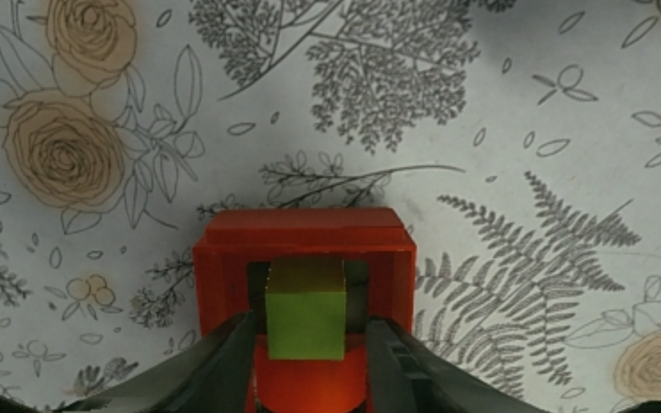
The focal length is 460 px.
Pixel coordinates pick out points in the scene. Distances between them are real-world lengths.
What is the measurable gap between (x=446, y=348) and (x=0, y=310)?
176 mm

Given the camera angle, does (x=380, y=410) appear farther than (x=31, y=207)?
No

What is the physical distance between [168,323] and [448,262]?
0.109 metres

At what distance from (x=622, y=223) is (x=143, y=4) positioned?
0.168 metres

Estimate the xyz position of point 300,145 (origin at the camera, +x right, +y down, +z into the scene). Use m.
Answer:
(-0.010, -0.019, 0.152)

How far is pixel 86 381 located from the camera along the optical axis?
184 mm

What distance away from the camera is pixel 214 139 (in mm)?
151

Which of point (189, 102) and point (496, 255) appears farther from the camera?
point (496, 255)

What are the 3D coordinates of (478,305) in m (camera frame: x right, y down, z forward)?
(0.055, 0.038, 0.175)

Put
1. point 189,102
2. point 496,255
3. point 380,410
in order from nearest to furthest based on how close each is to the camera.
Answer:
point 380,410 → point 189,102 → point 496,255

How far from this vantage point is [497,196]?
0.160 m

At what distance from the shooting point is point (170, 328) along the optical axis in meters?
0.175

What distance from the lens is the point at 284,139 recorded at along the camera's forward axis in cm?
15.2

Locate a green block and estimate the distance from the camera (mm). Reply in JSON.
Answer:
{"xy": [319, 328], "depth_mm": 143}

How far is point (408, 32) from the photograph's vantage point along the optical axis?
0.142 meters

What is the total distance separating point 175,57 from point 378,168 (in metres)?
0.071

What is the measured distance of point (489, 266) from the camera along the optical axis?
0.169 meters

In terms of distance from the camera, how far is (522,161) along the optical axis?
6.15 inches
